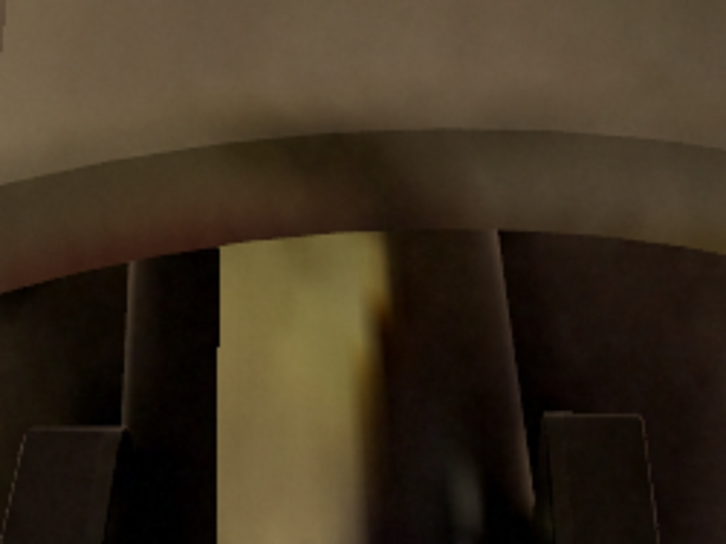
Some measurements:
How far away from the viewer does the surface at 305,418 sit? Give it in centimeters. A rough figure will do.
11 centimeters from the camera.
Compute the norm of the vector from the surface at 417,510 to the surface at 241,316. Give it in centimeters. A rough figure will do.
That's roughly 2 centimeters.
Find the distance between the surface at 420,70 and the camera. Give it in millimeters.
55 millimeters or so.
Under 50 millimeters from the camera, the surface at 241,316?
no
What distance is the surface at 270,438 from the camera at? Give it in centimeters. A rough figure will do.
Looks like 10 centimeters.
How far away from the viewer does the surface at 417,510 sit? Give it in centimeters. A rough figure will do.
10 centimeters from the camera.
